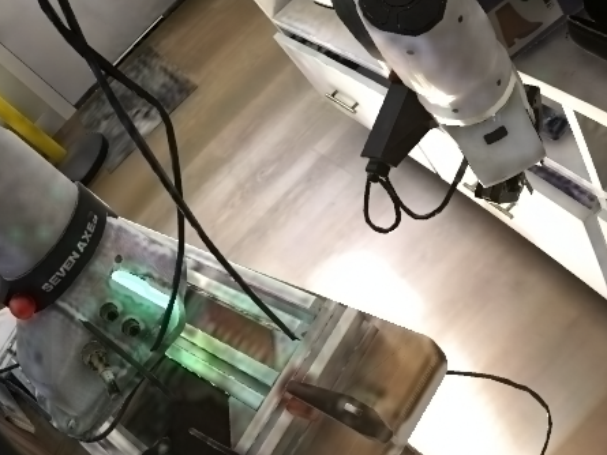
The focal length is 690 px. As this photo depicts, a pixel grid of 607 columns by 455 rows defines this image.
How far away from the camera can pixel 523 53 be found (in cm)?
84.9

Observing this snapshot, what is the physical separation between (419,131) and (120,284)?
310 millimetres

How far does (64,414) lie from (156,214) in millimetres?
1695

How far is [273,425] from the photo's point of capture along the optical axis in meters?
0.553

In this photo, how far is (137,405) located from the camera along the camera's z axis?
69.6cm

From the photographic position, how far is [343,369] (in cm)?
56.4

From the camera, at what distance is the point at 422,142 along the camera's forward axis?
1.387 m

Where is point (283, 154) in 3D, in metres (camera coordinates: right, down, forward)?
(-0.061, -0.221, 2.087)

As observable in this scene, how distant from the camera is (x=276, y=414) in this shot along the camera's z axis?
21.86 inches

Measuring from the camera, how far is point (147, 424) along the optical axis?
2.200 feet

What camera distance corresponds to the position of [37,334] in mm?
600

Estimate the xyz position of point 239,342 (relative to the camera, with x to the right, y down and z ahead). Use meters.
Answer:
(-0.063, 0.112, 0.667)

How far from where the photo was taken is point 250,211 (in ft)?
6.605

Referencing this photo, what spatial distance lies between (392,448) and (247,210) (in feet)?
5.049

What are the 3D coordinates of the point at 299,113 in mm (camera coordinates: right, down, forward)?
(-12, -360, 2167)
